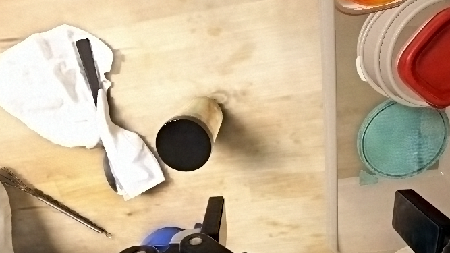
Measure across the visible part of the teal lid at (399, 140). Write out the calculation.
True size ~ 10.4 cm
Edge pixels: (358, 132), (445, 149)
Apparent size = sqrt((445 - 358)**2 + (149 - 132)**2) = 89 px
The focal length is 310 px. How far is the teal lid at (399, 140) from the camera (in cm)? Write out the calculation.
Depth = focal length * true size / apparent size = 310 * 10.4 / 89 = 36.2 cm
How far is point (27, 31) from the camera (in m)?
0.338
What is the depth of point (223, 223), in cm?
14.2
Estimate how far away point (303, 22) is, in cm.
32.3
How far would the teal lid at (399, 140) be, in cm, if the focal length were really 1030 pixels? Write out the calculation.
Depth = focal length * true size / apparent size = 1030 * 10.4 / 89 = 120.4 cm
